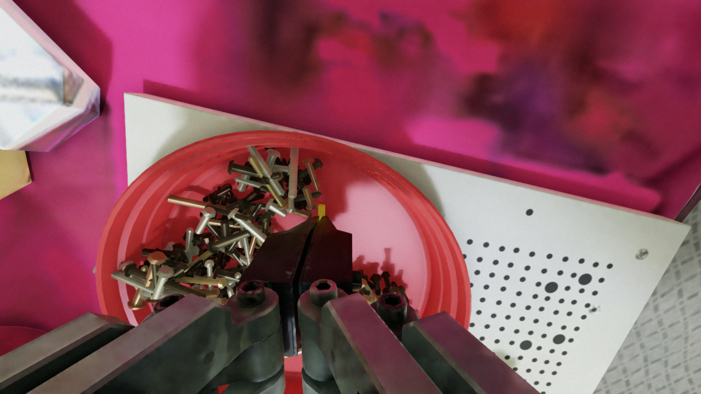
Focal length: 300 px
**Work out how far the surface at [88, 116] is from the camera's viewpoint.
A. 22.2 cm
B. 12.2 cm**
B. 12.2 cm

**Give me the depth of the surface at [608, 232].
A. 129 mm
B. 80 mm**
A. 129 mm

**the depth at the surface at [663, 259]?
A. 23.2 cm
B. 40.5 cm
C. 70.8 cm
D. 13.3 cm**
D. 13.3 cm

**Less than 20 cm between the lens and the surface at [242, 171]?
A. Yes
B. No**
A. Yes

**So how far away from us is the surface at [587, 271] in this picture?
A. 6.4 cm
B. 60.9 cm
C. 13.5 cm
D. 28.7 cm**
C. 13.5 cm

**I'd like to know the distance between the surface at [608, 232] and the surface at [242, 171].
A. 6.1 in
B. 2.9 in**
A. 6.1 in

